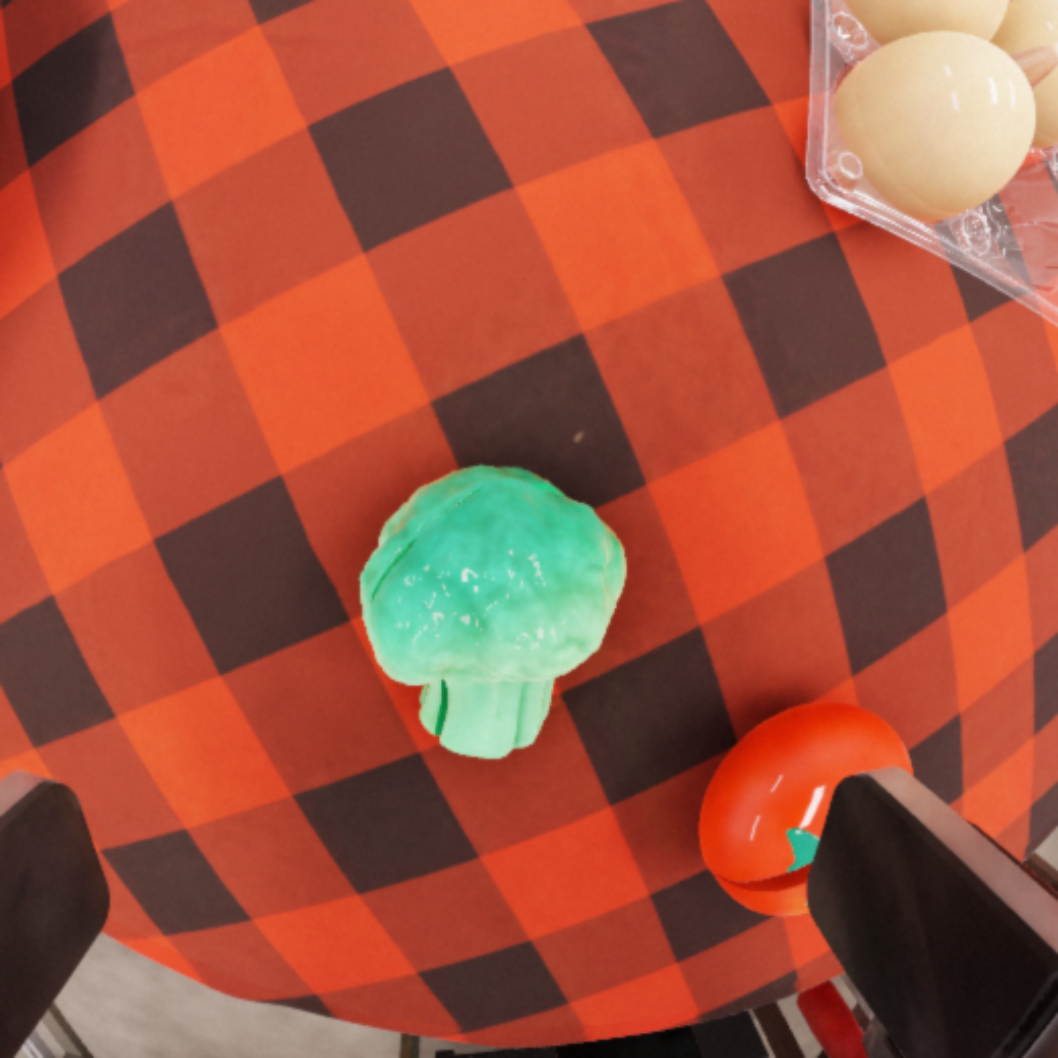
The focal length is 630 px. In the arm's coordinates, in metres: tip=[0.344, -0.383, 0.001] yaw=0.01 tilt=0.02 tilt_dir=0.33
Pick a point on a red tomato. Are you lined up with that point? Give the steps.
Red tomato: at (774, 900)
Going straight down, the gripper lands at: (457, 672)
Gap right in the picture: about 0.074 m
Gap up in the picture: about -0.064 m
Picture right, in the arm's axes = (cos(yaw), sin(yaw)) = (cos(0.01), sin(0.01)) = (1.000, 0.010)
Picture up, in the arm's axes = (-sin(yaw), cos(yaw)) = (-0.010, 1.000)
Move = gap right * picture right + gap up * picture up = 0.074 * (1.000, 0.010) + (-0.064) * (-0.010, 1.000) = (0.075, -0.063) m
Goal = tip + move = (0.344, -0.383) + (0.075, -0.063) = (0.419, -0.446) m
Distance to move = sqrt(0.075^2 + (-0.063)^2) = 0.098 m
Lined up (within 0.02 m)? 0.098 >= 0.02, so no
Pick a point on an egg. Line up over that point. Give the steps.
Egg: at (961, 108)
Going straight down, the gripper lands at: (457, 672)
Gap right in the picture: about 0.101 m
Gap up in the picture: about 0.112 m
Picture right, in the arm's axes = (cos(yaw), sin(yaw)) = (cos(0.01), sin(0.01)) = (1.000, 0.010)
Picture up, in the arm's axes = (-sin(yaw), cos(yaw)) = (-0.010, 1.000)
Move = gap right * picture right + gap up * picture up = 0.101 * (1.000, 0.010) + 0.112 * (-0.010, 1.000) = (0.100, 0.113) m
Goal = tip + move = (0.344, -0.383) + (0.100, 0.113) = (0.444, -0.270) m
Distance to move = sqrt(0.100^2 + 0.113^2) = 0.151 m
Lined up already (within 0.02 m)? 0.151 >= 0.02, so no
